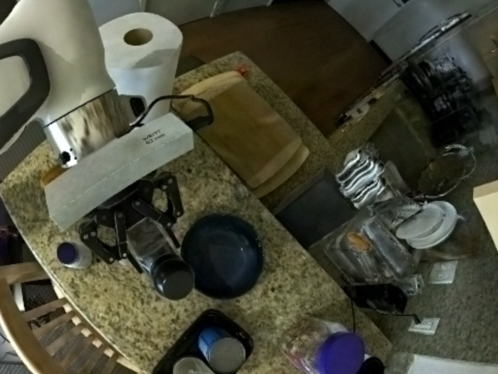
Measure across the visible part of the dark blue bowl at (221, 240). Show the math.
Real size ≈ 18.0 cm
Edge pixels: (207, 215), (241, 296)
Size in the image = √((241 - 207)² + (296 - 215)²) = 88 px
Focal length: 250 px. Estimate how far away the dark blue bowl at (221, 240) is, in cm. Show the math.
Depth = focal length · real size / size in the image = 250 · 18.0 / 88 = 51.1 cm
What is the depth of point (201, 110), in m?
0.692
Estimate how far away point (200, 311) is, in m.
0.512
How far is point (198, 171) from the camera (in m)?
0.571
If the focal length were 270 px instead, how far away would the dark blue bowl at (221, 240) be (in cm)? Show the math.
Depth = focal length · real size / size in the image = 270 · 18.0 / 88 = 55.2 cm
